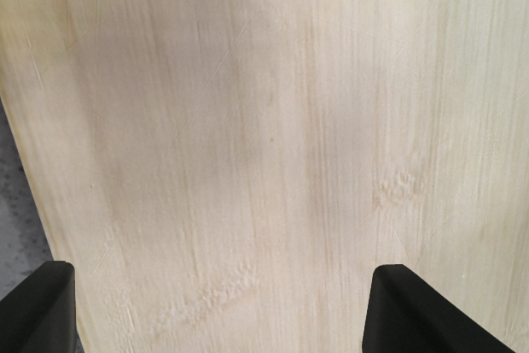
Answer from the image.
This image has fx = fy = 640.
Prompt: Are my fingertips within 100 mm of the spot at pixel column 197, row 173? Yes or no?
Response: yes

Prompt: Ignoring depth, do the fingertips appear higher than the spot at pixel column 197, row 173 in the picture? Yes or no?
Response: no

